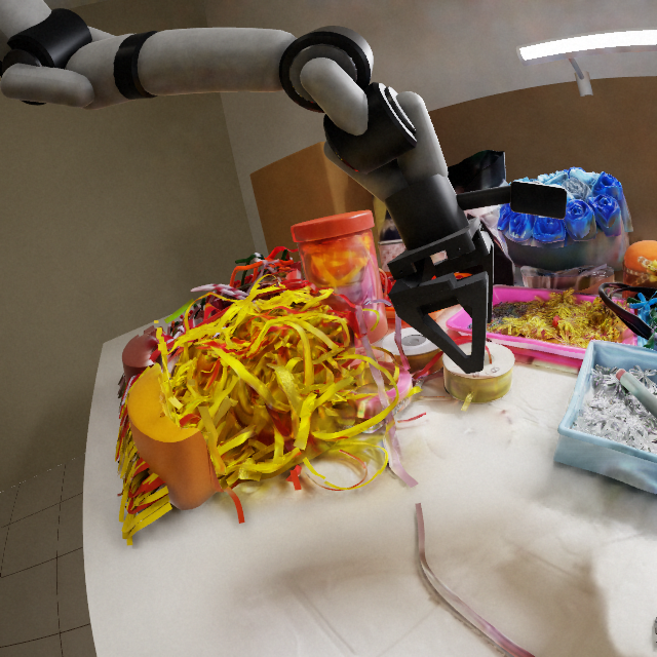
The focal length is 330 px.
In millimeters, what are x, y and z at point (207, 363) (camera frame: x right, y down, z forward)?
(-107, 31, 276)

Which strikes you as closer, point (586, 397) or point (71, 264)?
point (586, 397)

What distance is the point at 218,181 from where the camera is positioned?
66.13 inches

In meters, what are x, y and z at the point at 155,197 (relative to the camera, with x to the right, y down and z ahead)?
(-0.928, -0.702, 1.501)

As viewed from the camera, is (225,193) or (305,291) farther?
(225,193)

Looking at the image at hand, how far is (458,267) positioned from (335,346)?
141 mm

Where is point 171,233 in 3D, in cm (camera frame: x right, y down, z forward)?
(-85.2, -51.7, 160.1)

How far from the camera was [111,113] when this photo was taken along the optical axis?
122.4 centimetres

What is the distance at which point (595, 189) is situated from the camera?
0.29m

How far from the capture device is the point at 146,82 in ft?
0.59

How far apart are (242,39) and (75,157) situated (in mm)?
1753

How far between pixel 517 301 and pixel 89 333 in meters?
1.85

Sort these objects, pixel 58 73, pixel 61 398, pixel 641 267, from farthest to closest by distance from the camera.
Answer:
pixel 61 398
pixel 641 267
pixel 58 73

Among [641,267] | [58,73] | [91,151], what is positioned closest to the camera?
[58,73]

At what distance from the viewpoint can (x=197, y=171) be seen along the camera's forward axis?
1599 mm

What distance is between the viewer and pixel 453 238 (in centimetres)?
19.8

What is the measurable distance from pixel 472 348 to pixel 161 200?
1.79 m

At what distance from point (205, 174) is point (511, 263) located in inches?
67.10

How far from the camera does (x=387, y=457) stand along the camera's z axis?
222 millimetres

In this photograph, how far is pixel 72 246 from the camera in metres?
1.29

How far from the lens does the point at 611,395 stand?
0.19 meters

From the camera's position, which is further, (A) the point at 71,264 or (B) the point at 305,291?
(A) the point at 71,264

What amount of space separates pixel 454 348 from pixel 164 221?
1.76 metres
